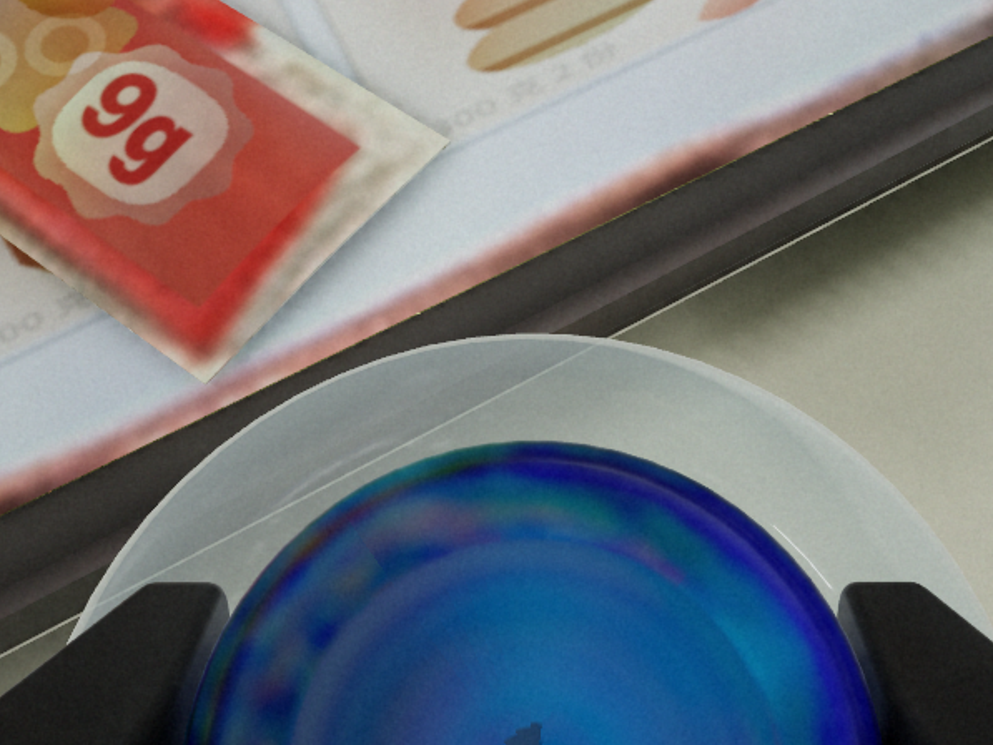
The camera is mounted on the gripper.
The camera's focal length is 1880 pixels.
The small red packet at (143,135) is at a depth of 12.3 inches.
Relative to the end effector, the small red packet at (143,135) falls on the left.
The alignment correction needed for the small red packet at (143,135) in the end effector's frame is 2.5 inches left and 1.7 inches down.
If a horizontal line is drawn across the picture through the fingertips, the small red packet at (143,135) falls above it.
